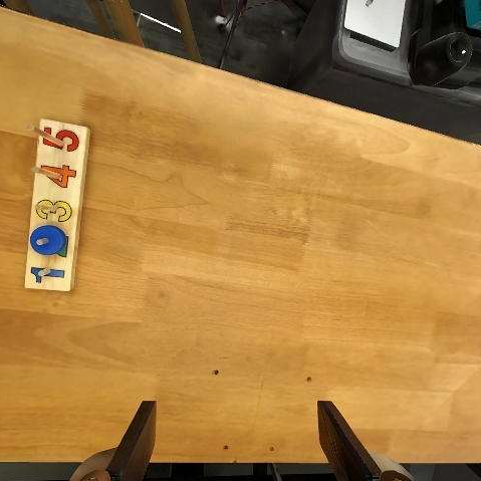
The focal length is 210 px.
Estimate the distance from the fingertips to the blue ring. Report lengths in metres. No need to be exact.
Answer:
0.27
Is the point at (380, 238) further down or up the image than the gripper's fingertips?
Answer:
up
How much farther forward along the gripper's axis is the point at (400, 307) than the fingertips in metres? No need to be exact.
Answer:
0.25
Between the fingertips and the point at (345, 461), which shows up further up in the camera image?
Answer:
the fingertips
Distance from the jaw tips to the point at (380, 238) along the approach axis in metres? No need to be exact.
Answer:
0.22
